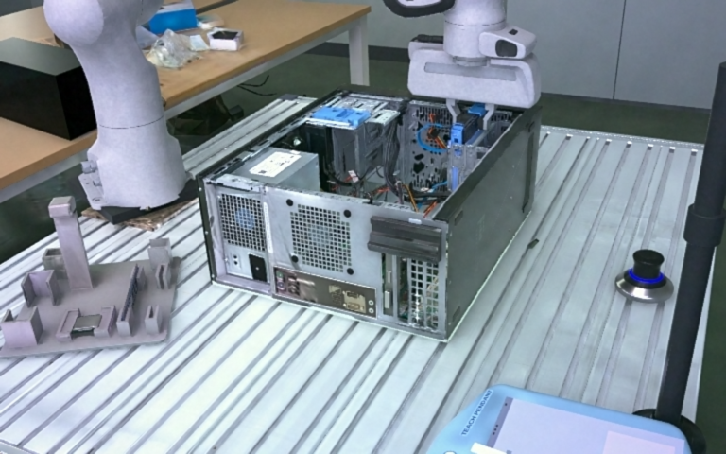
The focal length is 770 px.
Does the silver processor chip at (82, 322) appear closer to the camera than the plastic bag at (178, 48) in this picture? yes
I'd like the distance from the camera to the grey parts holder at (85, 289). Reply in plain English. The grey parts holder at (85, 289) is at a depth of 1099 mm.
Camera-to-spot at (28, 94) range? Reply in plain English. The camera is separated from the spot at (28, 94) by 1821 mm.
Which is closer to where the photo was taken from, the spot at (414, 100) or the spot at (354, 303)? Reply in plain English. Looking at the spot at (414, 100) and the spot at (354, 303), what sits nearer the lens is the spot at (354, 303).
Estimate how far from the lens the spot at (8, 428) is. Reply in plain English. The spot at (8, 428) is at a depth of 856 mm.
